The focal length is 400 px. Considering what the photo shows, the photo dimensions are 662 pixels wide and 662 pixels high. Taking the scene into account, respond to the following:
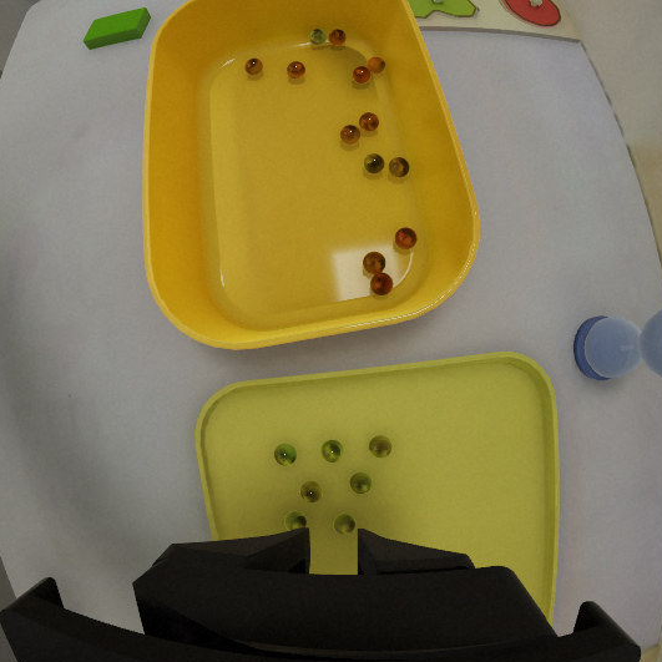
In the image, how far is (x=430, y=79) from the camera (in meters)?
0.176

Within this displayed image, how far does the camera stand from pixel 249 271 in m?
0.232

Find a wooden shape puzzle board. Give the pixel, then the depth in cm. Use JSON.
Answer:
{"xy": [488, 13], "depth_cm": 23.6}

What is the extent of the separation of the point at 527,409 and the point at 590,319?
0.071m

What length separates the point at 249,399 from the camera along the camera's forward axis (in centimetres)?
22.6

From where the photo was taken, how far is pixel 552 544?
202 millimetres

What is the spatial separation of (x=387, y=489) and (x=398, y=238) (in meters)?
0.143

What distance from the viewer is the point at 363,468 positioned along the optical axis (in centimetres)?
22.0

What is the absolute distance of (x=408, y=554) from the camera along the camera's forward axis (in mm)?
74

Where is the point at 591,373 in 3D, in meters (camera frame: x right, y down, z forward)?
(0.162, 0.027, 0.213)

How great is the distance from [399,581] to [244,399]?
0.177m

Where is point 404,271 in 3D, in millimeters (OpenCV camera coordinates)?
(42, -35, 228)

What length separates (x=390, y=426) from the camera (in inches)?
8.71

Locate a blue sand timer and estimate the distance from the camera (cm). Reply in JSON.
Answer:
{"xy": [600, 343], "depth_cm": 19.5}

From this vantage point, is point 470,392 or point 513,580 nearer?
point 513,580

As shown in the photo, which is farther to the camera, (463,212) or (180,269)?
(180,269)

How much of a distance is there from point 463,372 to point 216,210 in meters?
0.178

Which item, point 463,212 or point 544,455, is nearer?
point 463,212

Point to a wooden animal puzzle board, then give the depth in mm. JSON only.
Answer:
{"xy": [653, 652], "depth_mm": 190}

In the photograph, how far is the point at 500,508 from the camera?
0.214m
